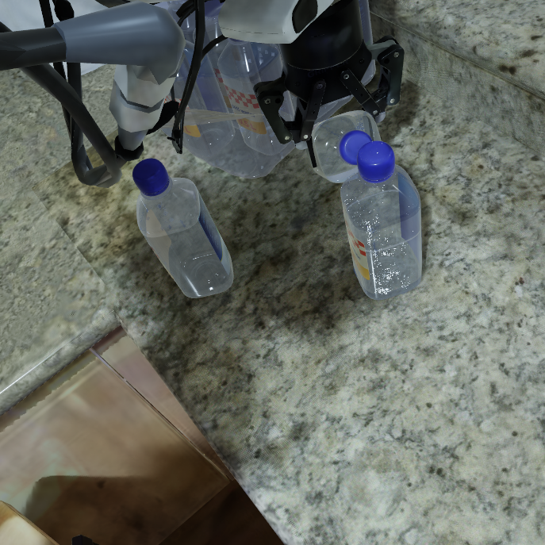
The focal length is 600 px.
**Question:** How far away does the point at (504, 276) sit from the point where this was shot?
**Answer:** 60.3 cm

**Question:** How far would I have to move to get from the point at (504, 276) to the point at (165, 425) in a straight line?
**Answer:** 61.7 cm

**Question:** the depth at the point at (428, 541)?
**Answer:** 48.8 cm

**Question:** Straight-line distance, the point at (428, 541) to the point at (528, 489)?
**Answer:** 9.3 cm

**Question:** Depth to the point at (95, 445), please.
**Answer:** 89.8 cm

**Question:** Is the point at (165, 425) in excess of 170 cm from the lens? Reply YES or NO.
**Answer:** NO

